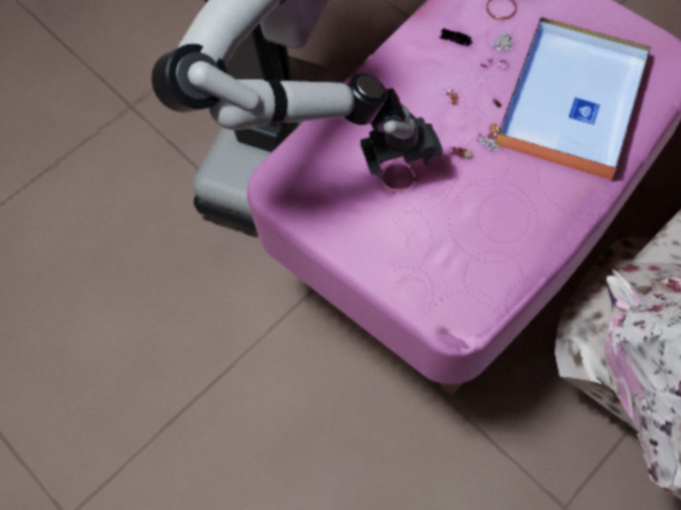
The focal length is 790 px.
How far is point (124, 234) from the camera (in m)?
2.115
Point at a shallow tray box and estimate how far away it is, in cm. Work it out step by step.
Position in the image: (565, 106)
Opposite edges: (517, 80), (632, 113)
Size in the image = √((632 - 517)² + (113 - 80)²) = 120 px
Physical size ≈ 24.0 cm
Distance from the camera = focal length · physical size / size in the image = 790 · 24.0 / 120 = 158.0 cm
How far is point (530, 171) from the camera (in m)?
1.524
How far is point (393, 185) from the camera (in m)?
1.513
